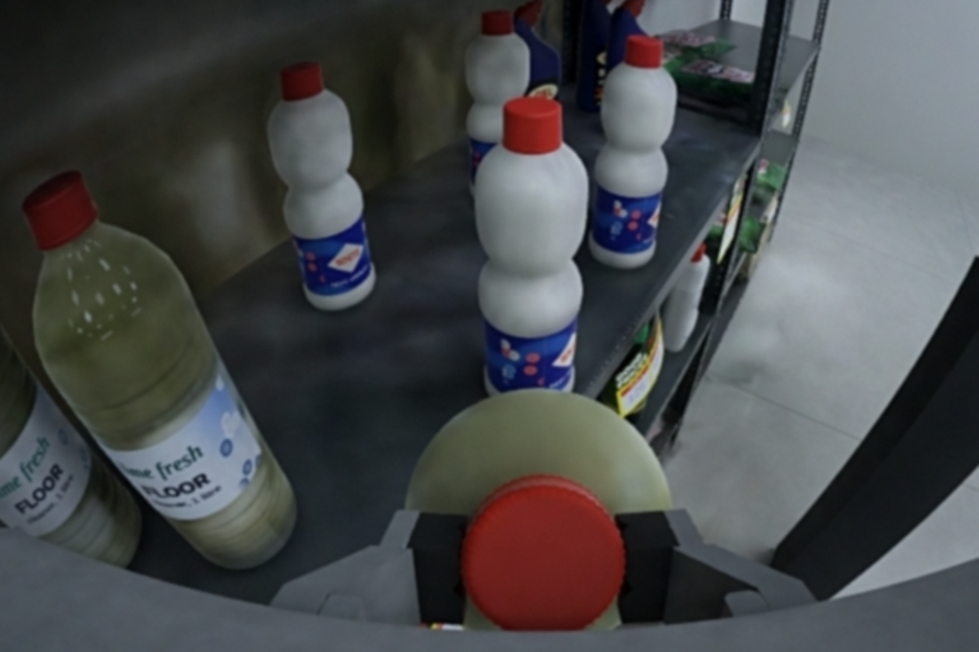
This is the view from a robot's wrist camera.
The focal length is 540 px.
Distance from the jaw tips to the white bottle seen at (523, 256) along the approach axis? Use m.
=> approx. 0.188 metres
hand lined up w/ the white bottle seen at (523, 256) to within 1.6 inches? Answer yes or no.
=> no
